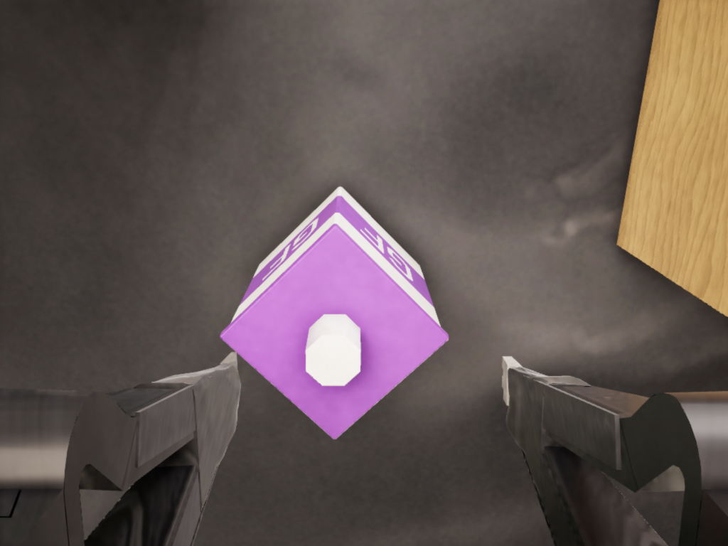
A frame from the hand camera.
From the lens, the purple white carton at (337, 360) is about 198 mm away.
The distance from the camera to the surface at (464, 467) is 326 mm.
The camera sees the surface at (301, 181) at a depth of 286 mm.
Checking the surface at (88, 218) against the surface at (663, 445), the farther from the camera turns out to be the surface at (88, 218).
Of the pair the surface at (704, 350) and the surface at (378, 237), the one farther out is the surface at (704, 350).
From the lens, the surface at (627, 222) is about 285 mm away.
